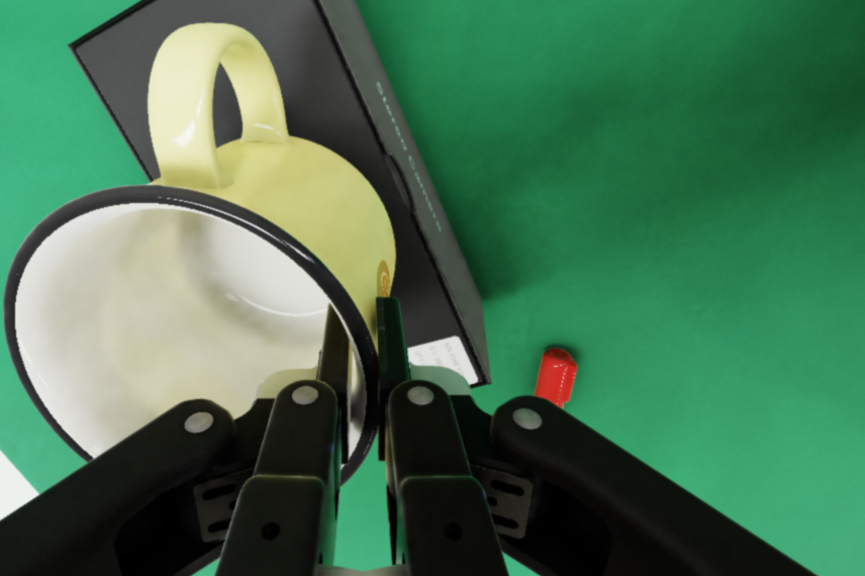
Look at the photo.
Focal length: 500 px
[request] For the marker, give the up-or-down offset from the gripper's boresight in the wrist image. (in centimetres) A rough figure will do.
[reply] down by 10 cm
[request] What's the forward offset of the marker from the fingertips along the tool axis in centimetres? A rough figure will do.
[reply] around 11 cm
